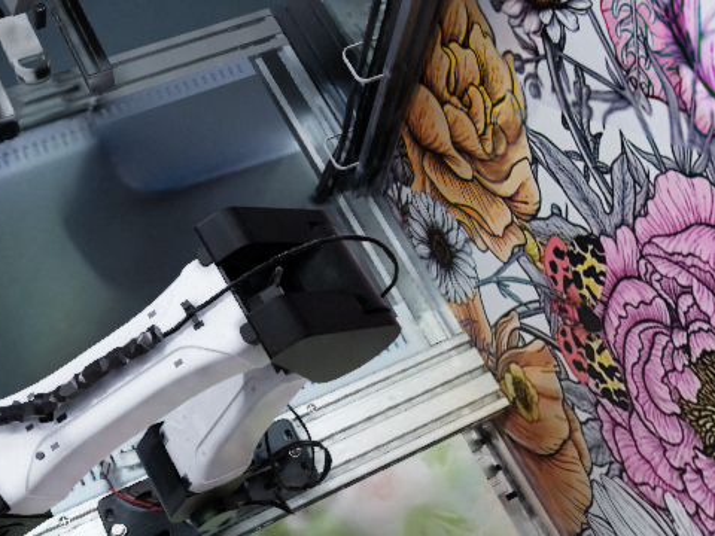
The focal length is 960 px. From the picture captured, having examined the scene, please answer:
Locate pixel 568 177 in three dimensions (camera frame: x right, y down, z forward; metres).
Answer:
(0.163, -0.070, 0.752)

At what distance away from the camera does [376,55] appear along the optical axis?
87.2 centimetres

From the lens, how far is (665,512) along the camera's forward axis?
80.1 cm

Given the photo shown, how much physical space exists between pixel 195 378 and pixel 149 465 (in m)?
0.27

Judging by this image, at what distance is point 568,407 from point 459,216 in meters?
0.21

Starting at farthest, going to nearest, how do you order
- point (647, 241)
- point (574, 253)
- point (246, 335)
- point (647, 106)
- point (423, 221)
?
point (423, 221), point (574, 253), point (647, 241), point (647, 106), point (246, 335)

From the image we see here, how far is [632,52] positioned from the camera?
0.64 meters

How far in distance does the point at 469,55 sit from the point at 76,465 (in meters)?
0.47

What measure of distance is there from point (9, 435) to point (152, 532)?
355mm

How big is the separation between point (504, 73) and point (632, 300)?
0.21 meters

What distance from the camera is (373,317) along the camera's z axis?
0.56 m

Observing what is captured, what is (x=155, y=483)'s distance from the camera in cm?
76.5

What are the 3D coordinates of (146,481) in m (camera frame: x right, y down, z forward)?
(-0.194, 0.197, 0.875)

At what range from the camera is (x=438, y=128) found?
0.91 metres

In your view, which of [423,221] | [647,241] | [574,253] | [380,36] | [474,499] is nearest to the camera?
[647,241]

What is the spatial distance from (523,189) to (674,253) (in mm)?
172

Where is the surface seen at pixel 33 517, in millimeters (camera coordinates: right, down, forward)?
(-190, 146, 553)

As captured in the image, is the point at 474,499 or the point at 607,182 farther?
the point at 474,499

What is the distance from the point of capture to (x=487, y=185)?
34.04 inches

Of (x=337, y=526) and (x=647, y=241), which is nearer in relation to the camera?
(x=647, y=241)

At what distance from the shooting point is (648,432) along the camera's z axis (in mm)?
780

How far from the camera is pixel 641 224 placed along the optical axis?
69.2cm

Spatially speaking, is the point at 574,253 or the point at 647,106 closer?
the point at 647,106
